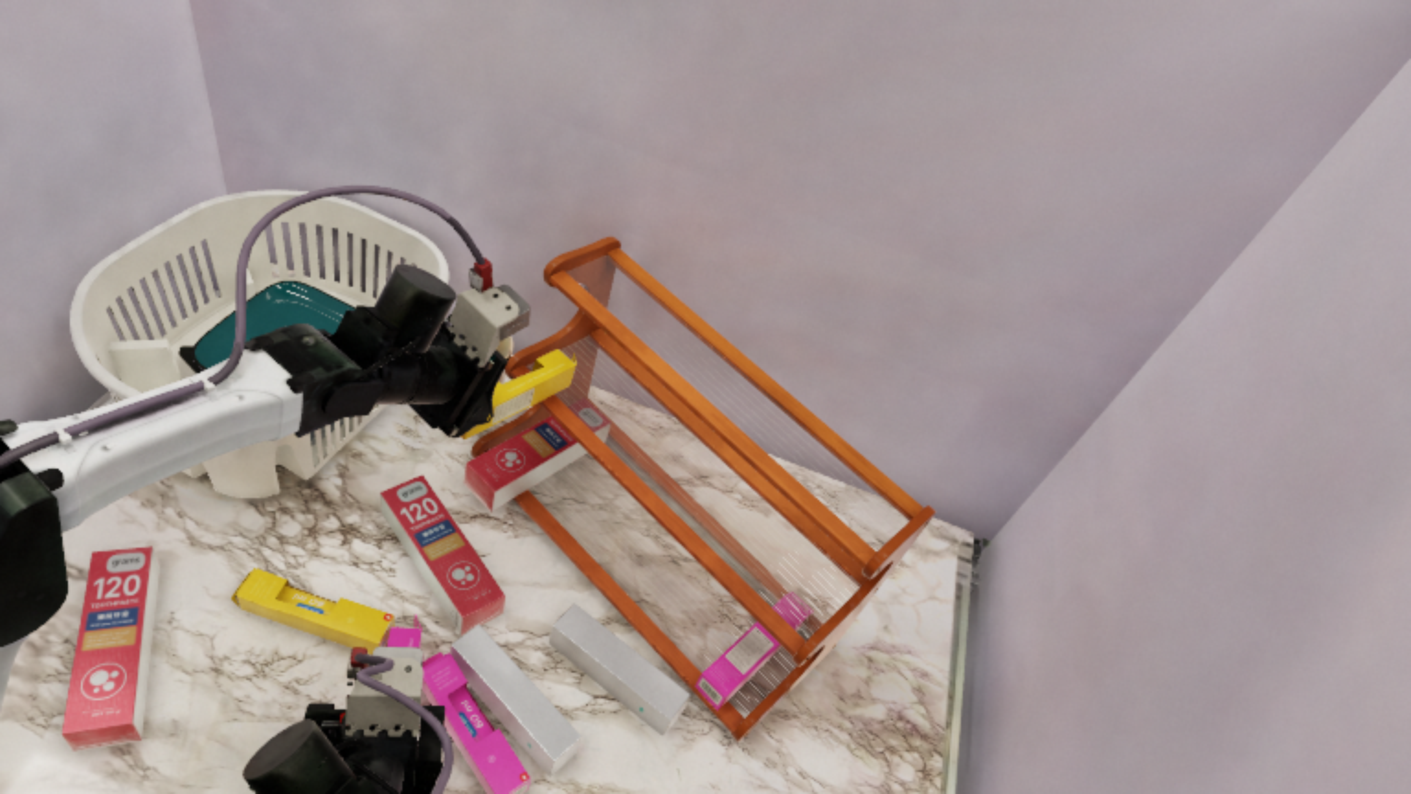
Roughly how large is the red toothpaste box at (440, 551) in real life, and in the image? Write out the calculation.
Actual span ~ 20.3 cm
Opposite edges: (396, 485), (487, 622)
Apparent span = sqrt((487 - 396)**2 + (622 - 485)**2) = 164 px
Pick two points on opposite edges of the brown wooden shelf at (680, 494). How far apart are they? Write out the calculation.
Actual span ~ 50.6 cm
Opposite edges: (515, 353), (844, 633)
Apparent span = sqrt((844 - 515)**2 + (633 - 353)**2) = 432 px
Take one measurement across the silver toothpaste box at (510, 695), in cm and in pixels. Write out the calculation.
Actual span ~ 17.5 cm
Opposite edges: (457, 637), (569, 760)
Apparent span = sqrt((569 - 457)**2 + (760 - 637)**2) = 166 px
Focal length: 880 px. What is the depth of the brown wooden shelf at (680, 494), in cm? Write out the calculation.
Depth = focal length * actual span / apparent span = 880 * 50.6 / 432 = 103.1 cm
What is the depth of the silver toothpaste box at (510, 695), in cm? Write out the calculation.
Depth = focal length * actual span / apparent span = 880 * 17.5 / 166 = 92.8 cm
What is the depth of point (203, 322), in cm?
119.8
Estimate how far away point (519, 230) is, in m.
1.14
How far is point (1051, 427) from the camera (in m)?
1.13
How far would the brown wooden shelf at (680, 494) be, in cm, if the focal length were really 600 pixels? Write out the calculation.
Depth = focal length * actual span / apparent span = 600 * 50.6 / 432 = 70.3 cm
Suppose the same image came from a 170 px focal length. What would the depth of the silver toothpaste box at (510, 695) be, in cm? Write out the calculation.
Depth = focal length * actual span / apparent span = 170 * 17.5 / 166 = 17.9 cm
